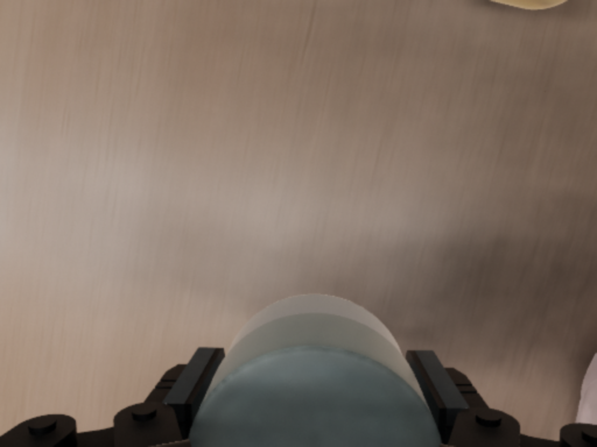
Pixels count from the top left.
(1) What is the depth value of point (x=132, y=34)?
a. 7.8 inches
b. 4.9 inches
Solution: a
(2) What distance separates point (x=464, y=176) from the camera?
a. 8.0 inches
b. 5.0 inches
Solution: a
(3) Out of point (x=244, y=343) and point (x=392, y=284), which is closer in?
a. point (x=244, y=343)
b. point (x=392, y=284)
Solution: a
